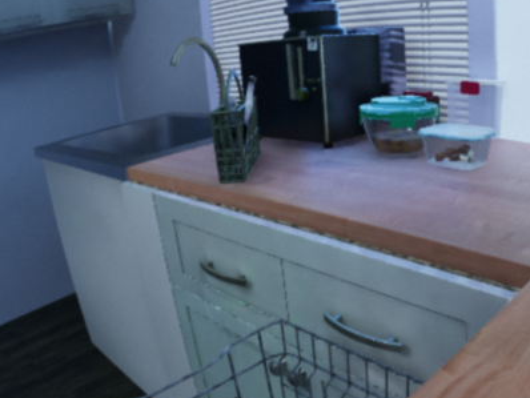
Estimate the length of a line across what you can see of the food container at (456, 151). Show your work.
True size ≈ 12.6 cm
Edge pixels: (423, 142), (488, 150)
Apparent size = √((488 − 423)² + (150 − 142)²) = 65 px
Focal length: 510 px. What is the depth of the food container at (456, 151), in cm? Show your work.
Depth = focal length × true size ÷ apparent size = 510 × 12.6 ÷ 65 = 98.9 cm
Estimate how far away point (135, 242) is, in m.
1.214
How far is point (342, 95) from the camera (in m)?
1.135
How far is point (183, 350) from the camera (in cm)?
123.8
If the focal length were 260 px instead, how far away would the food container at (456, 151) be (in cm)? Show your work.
Depth = focal length × true size ÷ apparent size = 260 × 12.6 ÷ 65 = 50.4 cm
